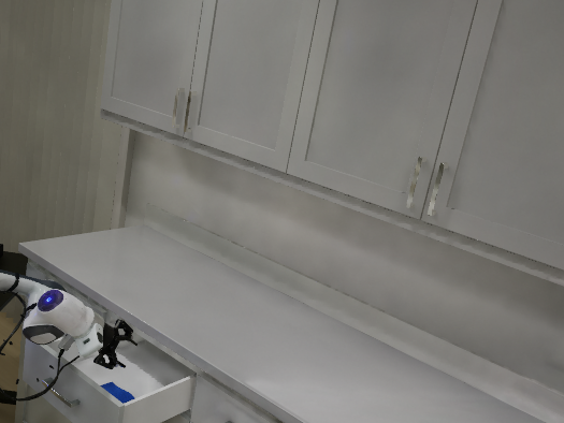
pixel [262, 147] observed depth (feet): 7
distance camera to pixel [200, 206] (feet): 9
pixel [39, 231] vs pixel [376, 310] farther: pixel [39, 231]
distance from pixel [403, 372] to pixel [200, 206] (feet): 4
